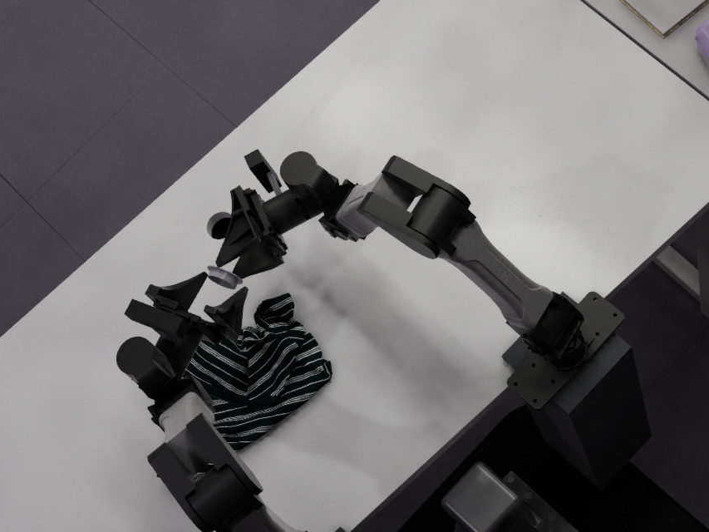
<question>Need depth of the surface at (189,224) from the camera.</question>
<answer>2.26 metres</answer>
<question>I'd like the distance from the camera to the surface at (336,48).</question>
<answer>2.31 metres</answer>
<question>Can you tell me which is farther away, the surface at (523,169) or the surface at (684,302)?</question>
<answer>the surface at (684,302)</answer>
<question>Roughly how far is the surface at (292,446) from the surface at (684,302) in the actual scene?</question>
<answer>1.08 metres</answer>
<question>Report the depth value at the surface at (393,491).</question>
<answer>1.98 metres</answer>
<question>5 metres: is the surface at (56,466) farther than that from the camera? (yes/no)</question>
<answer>no</answer>
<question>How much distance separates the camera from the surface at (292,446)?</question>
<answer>2.05 metres</answer>
